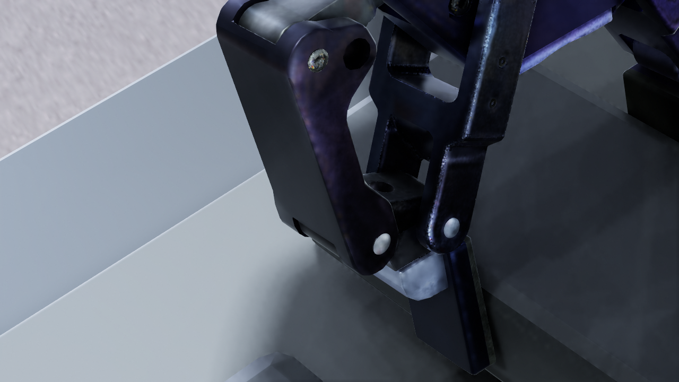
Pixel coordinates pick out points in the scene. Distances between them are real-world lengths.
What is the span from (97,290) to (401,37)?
0.140 m

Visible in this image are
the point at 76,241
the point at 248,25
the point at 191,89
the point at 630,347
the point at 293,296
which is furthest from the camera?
the point at 191,89

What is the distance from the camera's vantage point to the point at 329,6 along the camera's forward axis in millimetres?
361

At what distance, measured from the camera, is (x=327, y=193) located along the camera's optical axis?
1.212 feet

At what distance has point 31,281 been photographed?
546mm

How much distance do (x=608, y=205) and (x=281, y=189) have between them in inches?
3.19

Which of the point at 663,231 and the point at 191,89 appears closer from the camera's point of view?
the point at 663,231

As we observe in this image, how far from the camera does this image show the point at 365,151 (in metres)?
0.453

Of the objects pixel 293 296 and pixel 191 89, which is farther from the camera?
pixel 191 89

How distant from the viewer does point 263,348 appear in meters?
0.474

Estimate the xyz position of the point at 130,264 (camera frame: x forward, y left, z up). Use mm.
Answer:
(505, 56, -20)

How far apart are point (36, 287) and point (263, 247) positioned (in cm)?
8.1

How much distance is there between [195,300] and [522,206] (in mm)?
104

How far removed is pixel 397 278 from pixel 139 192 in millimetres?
185

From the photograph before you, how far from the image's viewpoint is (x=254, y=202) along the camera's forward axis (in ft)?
1.691

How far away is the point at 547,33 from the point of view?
0.395 m

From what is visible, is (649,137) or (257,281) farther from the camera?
(257,281)

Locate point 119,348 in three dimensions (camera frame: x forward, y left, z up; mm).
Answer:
(482, 57, -41)

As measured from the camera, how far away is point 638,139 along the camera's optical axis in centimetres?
43.8

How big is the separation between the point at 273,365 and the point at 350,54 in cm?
8.0

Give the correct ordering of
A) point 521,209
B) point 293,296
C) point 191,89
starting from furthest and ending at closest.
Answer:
point 191,89
point 293,296
point 521,209

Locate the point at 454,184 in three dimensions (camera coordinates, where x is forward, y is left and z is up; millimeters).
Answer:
(391, -24, 1)

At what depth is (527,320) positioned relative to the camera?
40.5 cm
